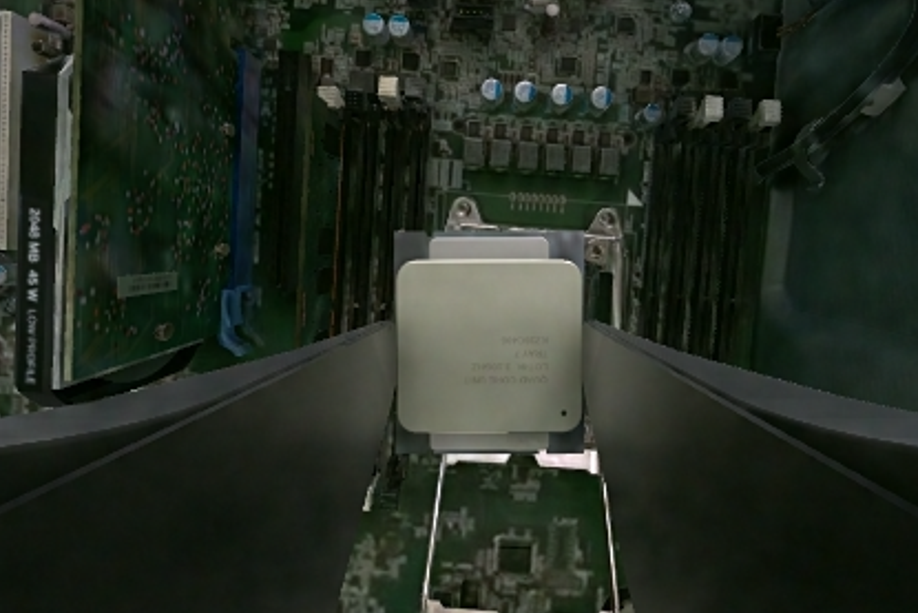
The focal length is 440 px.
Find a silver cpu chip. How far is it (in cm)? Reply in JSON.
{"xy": [489, 381], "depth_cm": 9.9}
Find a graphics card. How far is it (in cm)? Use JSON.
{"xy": [147, 213], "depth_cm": 12.3}
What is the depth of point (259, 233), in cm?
17.3
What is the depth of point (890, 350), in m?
0.116
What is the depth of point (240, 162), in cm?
16.1
